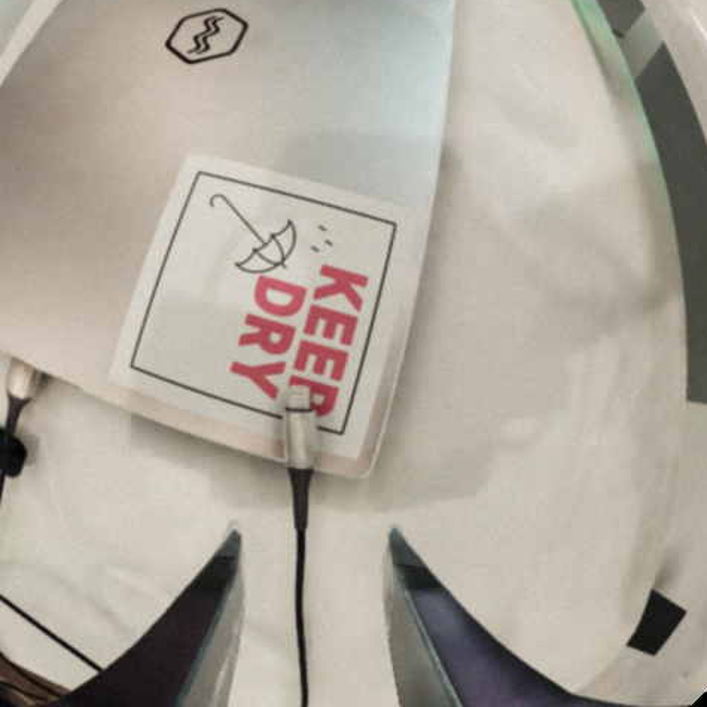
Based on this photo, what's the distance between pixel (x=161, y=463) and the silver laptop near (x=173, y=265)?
0.079 m
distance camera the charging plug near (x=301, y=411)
0.122 m
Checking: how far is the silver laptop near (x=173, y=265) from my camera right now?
0.125 m
